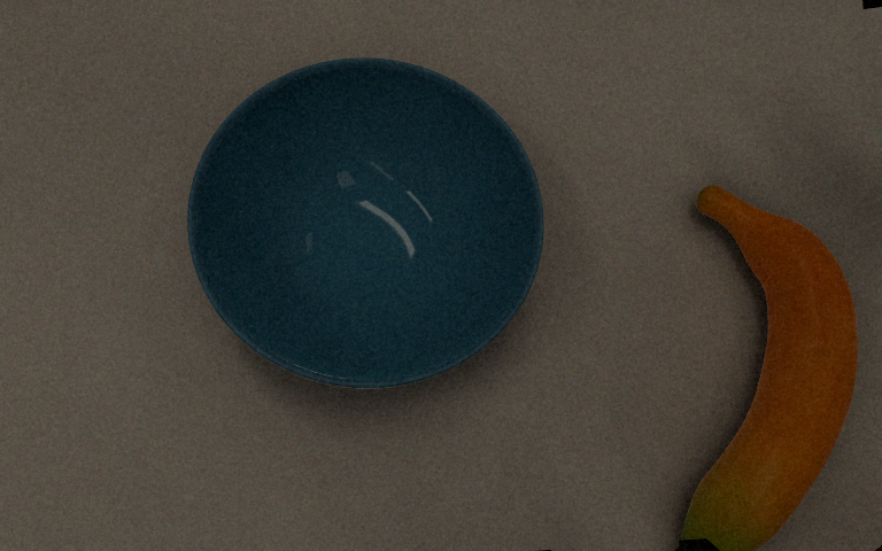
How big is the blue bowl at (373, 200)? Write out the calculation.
Actual size ≈ 14.8 cm
Edges: (187, 223), (544, 223)
Size in the image = 544 - 187 = 357 px
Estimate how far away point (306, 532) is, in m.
0.310
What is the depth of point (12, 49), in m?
0.363
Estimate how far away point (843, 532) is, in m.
0.336
